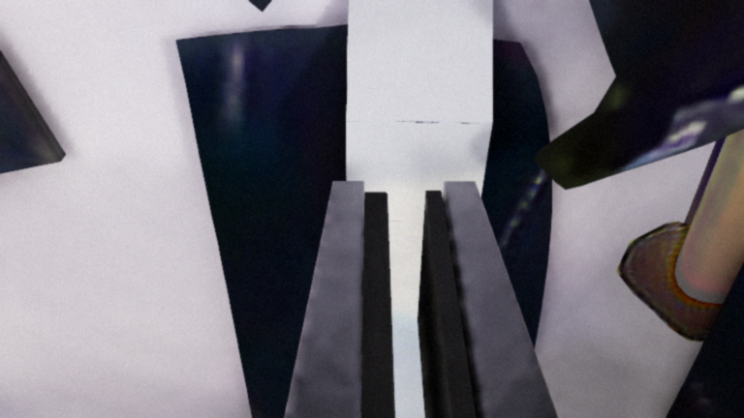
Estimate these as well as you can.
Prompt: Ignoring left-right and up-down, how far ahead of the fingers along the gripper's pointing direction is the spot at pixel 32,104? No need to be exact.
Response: 0.03 metres ahead.

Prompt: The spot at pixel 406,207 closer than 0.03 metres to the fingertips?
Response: Yes.

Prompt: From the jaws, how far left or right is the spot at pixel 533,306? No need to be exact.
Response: It's 0.03 metres to the right.

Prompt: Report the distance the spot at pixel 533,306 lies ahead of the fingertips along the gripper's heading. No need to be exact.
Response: Still 0.03 metres.

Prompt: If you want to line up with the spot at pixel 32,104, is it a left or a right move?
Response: Left, I think.

